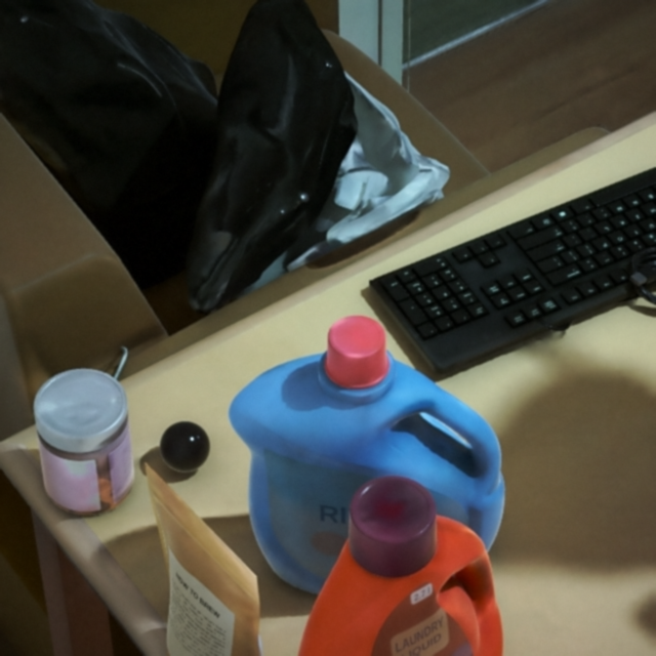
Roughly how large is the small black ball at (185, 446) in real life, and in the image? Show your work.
Real size ≈ 4.8 cm
Opposite edges: (185, 421), (185, 472)
Size in the image = 472 − 421 = 51 px
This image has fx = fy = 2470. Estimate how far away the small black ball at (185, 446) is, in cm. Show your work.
Depth = focal length × real size / size in the image = 2470 × 4.8 / 51 = 232.5 cm
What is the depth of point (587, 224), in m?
2.56
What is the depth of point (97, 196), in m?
2.81
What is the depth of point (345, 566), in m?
2.00
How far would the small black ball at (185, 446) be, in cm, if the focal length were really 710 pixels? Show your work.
Depth = focal length × real size / size in the image = 710 × 4.8 / 51 = 66.8 cm
